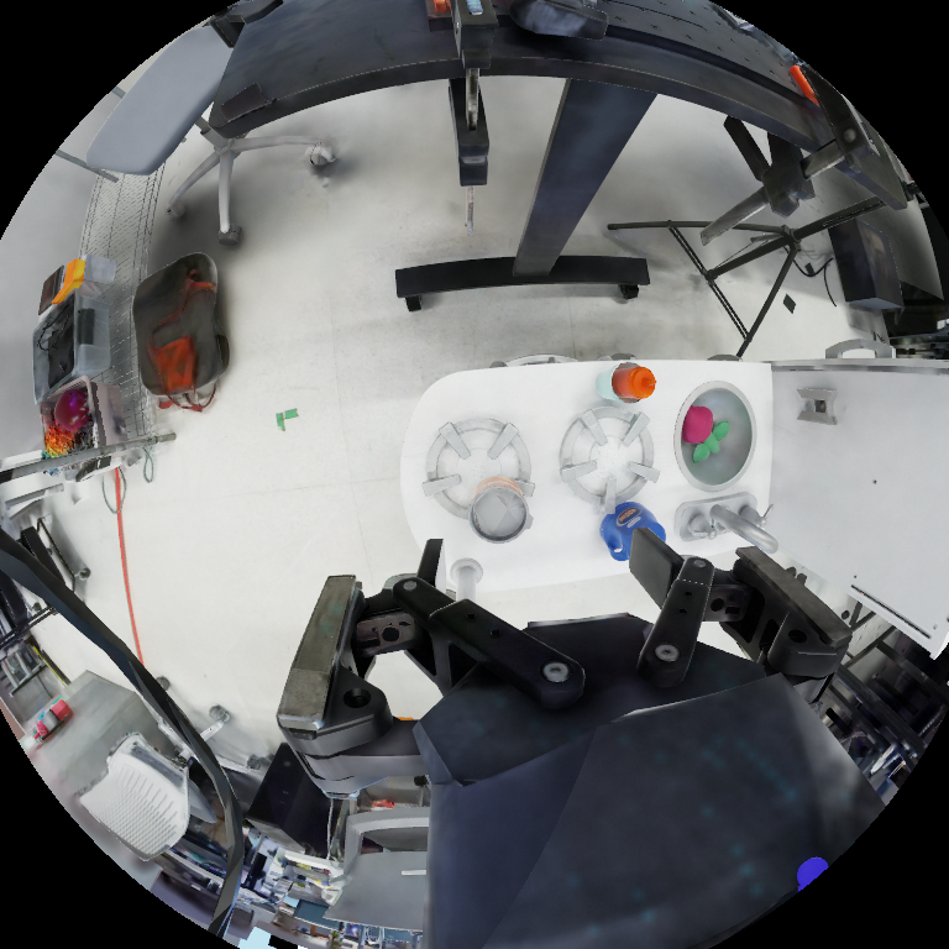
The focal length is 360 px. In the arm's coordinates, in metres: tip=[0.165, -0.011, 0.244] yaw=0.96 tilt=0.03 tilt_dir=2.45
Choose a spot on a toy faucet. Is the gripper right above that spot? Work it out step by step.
Toy faucet: pixel (769, 544)
Where the gripper would land: (498, 453)
Error right in the image: about 0.299 m
Error up in the image: about -0.086 m
Image right, in the arm's axes = (cos(yaw), sin(yaw)) = (cos(0.96), sin(0.96)) = (0.574, 0.819)
Image up, in the arm's axes = (-sin(yaw), cos(yaw)) = (-0.819, 0.574)
Move = error right * image right + error up * image up = 0.299 * (0.574, 0.819) + (-0.086) * (-0.819, 0.574) = (0.242, 0.196) m
New position = tip + move = (0.165, -0.011) + (0.242, 0.196) = (0.407, 0.185) m
Length of the move = sqrt(0.242^2 + 0.196^2) = 0.311 m
Lined up (within 0.02 m)? 0.311 >= 0.02, so no
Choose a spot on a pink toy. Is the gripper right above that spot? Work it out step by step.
Pink toy: pixel (704, 435)
Where the gripper would land: (498, 453)
Error right in the image: about 0.317 m
Error up in the image: about 0.013 m
Image right, in the arm's axes = (cos(yaw), sin(yaw)) = (cos(0.96), sin(0.96)) = (0.574, 0.819)
Image up, in the arm's axes = (-sin(yaw), cos(yaw)) = (-0.819, 0.574)
Move = error right * image right + error up * image up = 0.317 * (0.574, 0.819) + 0.013 * (-0.819, 0.574) = (0.171, 0.267) m
New position = tip + move = (0.165, -0.011) + (0.171, 0.267) = (0.336, 0.256) m
Length of the move = sqrt(0.171^2 + 0.267^2) = 0.317 m
Lined up (within 0.02 m)? 0.317 >= 0.02, so no
